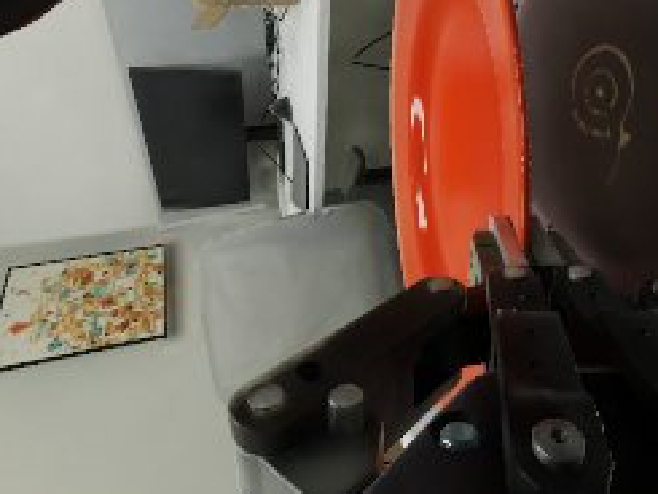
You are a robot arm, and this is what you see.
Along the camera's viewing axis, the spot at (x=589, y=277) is 12 centimetres out.
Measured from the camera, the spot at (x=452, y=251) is 29 centimetres away.
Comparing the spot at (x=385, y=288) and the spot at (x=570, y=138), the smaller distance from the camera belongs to the spot at (x=570, y=138).
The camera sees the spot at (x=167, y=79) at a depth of 176 centimetres.
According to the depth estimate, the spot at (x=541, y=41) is 35 centimetres from the camera.
